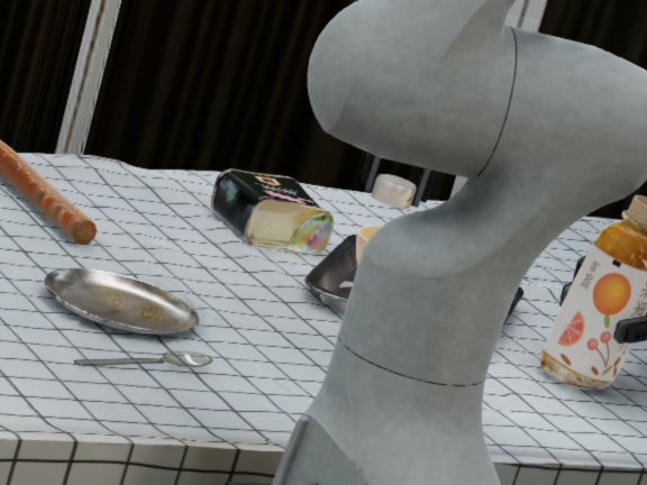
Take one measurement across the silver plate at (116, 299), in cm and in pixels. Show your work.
Actual size ~ 13.8 cm
Opposite edges: (45, 282), (198, 321)
Size in the image = sqrt((198 - 45)**2 + (321 - 282)**2) = 158 px
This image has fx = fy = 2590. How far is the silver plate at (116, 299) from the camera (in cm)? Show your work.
Distance = focal length * actual size / size in the image = 2590 * 13.8 / 158 = 226.2 cm
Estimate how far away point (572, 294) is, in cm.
237.5
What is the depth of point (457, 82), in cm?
174.7
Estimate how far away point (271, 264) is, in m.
2.499
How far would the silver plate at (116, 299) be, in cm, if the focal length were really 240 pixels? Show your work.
Distance = focal length * actual size / size in the image = 240 * 13.8 / 158 = 21.0 cm
